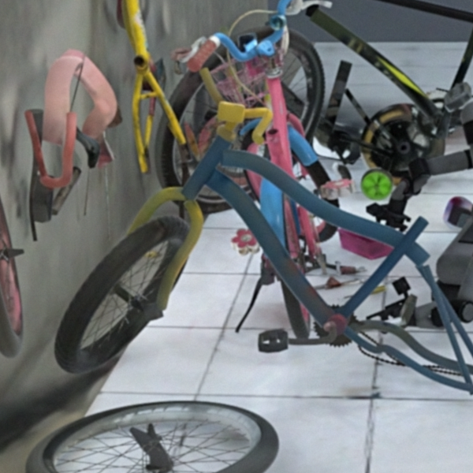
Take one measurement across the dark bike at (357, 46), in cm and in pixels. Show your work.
True size ≈ 53.3 cm
Edges: (314, 11), (436, 111)
Size in pixels = √((436 − 314)² + (111 − 11)²) = 158 px
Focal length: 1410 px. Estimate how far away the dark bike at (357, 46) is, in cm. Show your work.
Distance = focal length × true size / size in pixels = 1410 × 53.3 / 158 = 475.7 cm
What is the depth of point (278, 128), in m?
4.203
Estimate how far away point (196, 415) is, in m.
3.388
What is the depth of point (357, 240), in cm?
455.2
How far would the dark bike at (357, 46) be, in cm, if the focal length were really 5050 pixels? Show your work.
Distance = focal length × true size / size in pixels = 5050 × 53.3 / 158 = 1703.6 cm
